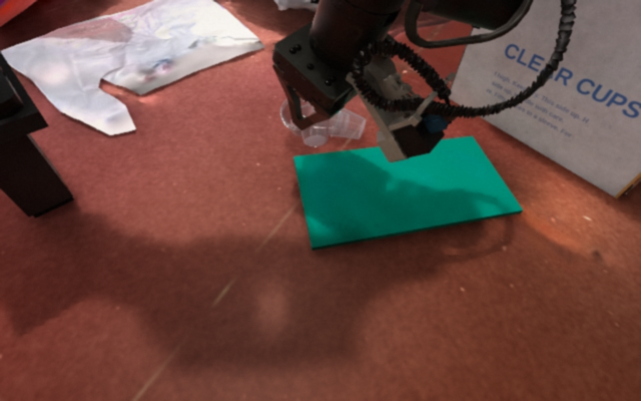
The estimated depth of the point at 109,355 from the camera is 11.3 inches.
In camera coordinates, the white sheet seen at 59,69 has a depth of 20.1 inches.
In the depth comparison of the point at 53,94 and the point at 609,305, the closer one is the point at 609,305.
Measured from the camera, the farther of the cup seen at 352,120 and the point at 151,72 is the point at 151,72.
